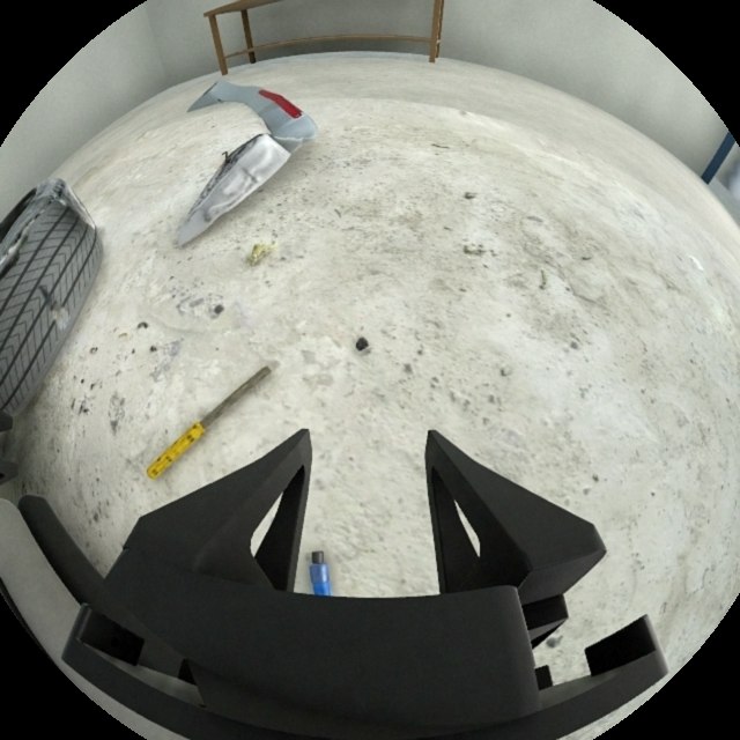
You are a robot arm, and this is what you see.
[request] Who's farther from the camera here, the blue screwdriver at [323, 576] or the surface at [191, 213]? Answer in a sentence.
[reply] The surface at [191, 213] lies farther out.
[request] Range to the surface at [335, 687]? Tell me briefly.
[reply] About 0.9 in.
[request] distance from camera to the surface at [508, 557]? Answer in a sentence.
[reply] I'd say 1.7 in.
